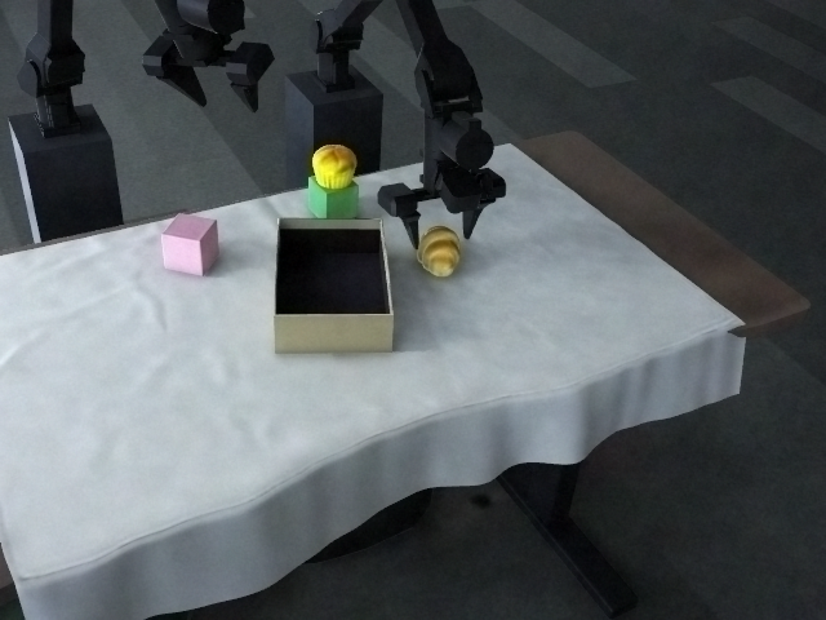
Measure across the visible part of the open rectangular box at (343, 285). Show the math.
Physical size ≈ 16.8 cm
Edges: (275, 285), (391, 285)
Size in the image = 391 − 275 = 116 px
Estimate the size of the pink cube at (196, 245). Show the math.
Physical size ≈ 9.1 cm
Edges: (161, 238), (219, 250)
Size in the image = √((219 − 161)² + (250 − 238)²) = 59 px
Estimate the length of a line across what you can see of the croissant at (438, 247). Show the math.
Physical size ≈ 7.6 cm
Edges: (438, 226), (438, 276)
Size in the image = 276 − 226 = 50 px
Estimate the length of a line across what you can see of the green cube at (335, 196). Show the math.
Physical size ≈ 8.2 cm
Edges: (308, 196), (358, 196)
Size in the image = 358 − 308 = 50 px
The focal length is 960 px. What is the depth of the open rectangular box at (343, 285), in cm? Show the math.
Distance = focal length × physical size ÷ size in the image = 960 × 16.8 ÷ 116 = 139.0 cm
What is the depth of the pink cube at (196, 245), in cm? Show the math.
Distance = focal length × physical size ÷ size in the image = 960 × 9.1 ÷ 59 = 148.1 cm
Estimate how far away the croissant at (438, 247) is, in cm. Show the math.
Distance = focal length × physical size ÷ size in the image = 960 × 7.6 ÷ 50 = 145.9 cm
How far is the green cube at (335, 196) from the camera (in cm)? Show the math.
Distance = focal length × physical size ÷ size in the image = 960 × 8.2 ÷ 50 = 157.4 cm
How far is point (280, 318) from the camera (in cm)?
125.0
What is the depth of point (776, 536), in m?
2.07
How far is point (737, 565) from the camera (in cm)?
200.5
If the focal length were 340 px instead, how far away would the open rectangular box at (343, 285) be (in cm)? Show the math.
Distance = focal length × physical size ÷ size in the image = 340 × 16.8 ÷ 116 = 49.2 cm
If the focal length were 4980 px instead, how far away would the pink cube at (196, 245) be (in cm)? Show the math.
Distance = focal length × physical size ÷ size in the image = 4980 × 9.1 ÷ 59 = 768.1 cm
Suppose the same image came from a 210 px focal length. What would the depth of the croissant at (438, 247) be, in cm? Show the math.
Distance = focal length × physical size ÷ size in the image = 210 × 7.6 ÷ 50 = 31.9 cm
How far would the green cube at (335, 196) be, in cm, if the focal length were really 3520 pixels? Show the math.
Distance = focal length × physical size ÷ size in the image = 3520 × 8.2 ÷ 50 = 577.3 cm
